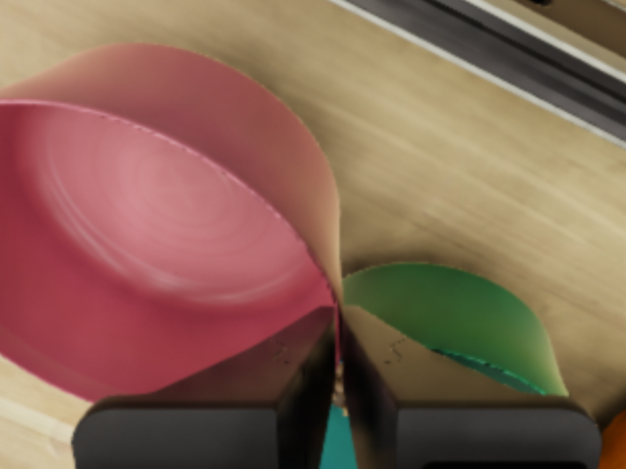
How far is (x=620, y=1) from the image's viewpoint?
0.163m

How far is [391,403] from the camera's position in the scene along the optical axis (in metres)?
0.096

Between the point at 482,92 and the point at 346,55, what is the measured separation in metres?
0.042

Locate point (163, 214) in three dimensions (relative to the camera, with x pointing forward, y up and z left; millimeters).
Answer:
(211, 7, 47)

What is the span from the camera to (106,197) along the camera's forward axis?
21.3 cm

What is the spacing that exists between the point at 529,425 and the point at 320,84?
0.136m

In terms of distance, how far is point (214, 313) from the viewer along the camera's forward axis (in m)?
0.230

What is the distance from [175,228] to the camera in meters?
0.215

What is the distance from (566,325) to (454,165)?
0.086 m

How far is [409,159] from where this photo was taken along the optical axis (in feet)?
0.702

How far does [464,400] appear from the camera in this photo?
9.3 cm

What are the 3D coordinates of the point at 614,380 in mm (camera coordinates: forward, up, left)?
(265, -59, -122)

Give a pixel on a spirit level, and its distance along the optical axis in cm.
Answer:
[442,3], 13.3 cm

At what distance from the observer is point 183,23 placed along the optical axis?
0.654ft

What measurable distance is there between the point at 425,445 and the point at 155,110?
8.4cm
